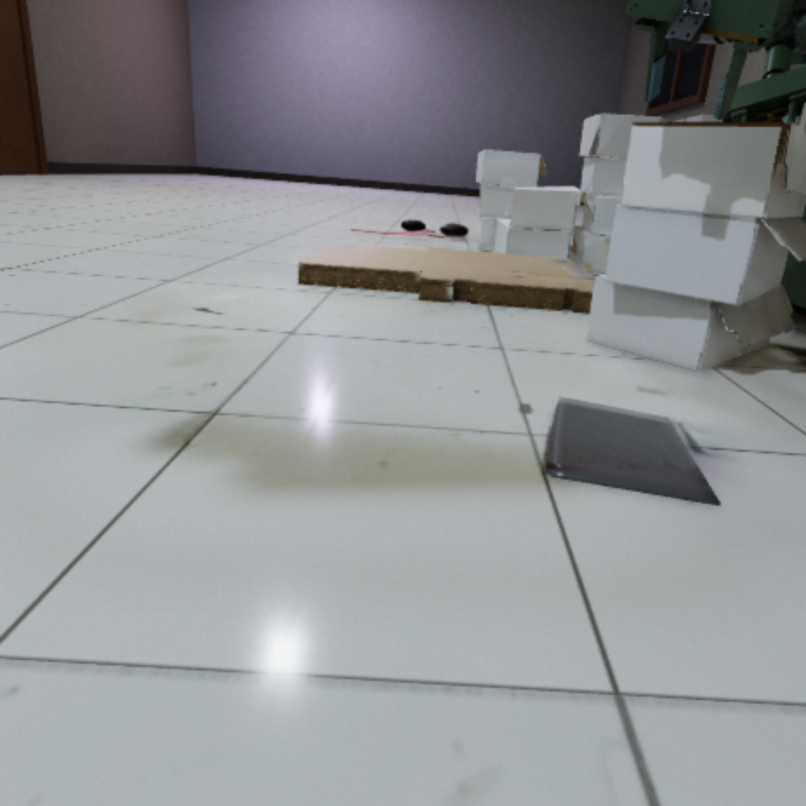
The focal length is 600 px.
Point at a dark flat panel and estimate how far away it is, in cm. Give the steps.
Pixel: (584, 452)
Edge pixels: (550, 435), (694, 460)
Span in the image = sqrt((694 - 550)**2 + (460 - 435)**2) = 146 px
Actual span ~ 13.2 cm
Depth = focal length * actual span / span in the image = 600 * 13.2 / 146 = 54.2 cm
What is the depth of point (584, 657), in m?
0.315
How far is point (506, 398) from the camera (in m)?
0.676
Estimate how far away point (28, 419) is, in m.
0.531
